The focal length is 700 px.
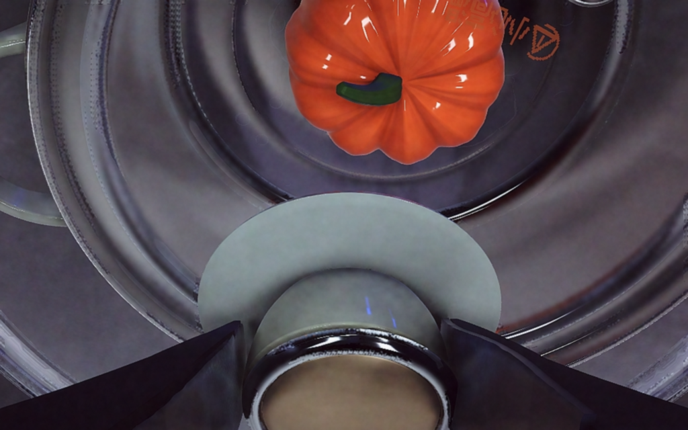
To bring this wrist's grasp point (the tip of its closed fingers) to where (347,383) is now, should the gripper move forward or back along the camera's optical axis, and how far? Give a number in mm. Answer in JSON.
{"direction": "back", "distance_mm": 26}

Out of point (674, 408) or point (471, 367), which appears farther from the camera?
point (471, 367)

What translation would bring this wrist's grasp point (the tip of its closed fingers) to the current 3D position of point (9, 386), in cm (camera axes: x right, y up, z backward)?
(-22.8, -9.0, -31.7)

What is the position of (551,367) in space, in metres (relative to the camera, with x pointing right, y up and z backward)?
(0.034, -0.025, -0.116)

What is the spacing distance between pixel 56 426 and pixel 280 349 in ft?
0.17

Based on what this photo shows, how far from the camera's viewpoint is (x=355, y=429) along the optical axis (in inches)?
5.59

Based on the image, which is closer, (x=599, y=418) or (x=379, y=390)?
(x=599, y=418)

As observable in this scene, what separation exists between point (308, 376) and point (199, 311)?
1.67 inches

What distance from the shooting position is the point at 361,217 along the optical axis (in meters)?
0.15

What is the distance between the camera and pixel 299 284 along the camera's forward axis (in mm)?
151

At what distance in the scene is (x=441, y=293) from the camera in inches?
6.26

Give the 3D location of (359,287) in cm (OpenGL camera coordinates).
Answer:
(0.3, -1.5, -14.3)

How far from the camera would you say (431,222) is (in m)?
0.15

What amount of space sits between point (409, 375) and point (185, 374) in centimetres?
4.4

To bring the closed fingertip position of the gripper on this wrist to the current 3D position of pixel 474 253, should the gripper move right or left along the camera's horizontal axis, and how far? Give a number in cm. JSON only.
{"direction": "right", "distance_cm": 2.8}

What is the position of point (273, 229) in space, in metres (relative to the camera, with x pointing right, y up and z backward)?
(-0.015, -0.003, -0.150)

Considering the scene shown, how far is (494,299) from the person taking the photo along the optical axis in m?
0.16

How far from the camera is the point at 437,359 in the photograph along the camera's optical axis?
135 mm

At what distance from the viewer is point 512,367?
11.3 centimetres

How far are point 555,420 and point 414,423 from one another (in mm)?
50

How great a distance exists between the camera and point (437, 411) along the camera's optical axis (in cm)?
14.2

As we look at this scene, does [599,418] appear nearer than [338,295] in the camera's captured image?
Yes

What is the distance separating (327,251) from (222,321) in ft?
0.11

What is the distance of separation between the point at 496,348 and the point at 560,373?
1.1cm

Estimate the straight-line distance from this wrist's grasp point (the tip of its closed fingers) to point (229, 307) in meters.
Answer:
0.03
